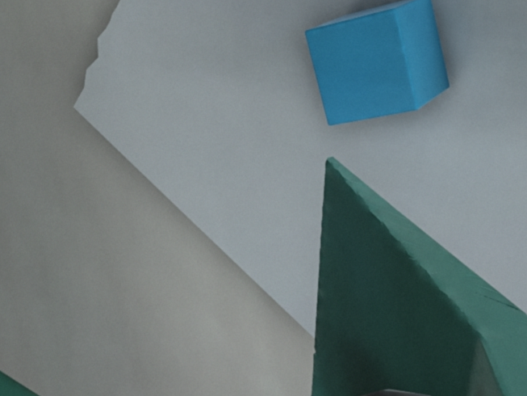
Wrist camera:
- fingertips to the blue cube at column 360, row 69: 2.7 cm right, 0.7 cm up, 6.5 cm forward
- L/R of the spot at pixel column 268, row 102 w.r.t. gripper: right
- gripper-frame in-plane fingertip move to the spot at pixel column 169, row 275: 1.6 cm left, 7.5 cm down
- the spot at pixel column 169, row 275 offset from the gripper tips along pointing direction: 11.6 cm
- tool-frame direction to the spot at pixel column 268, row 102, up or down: down
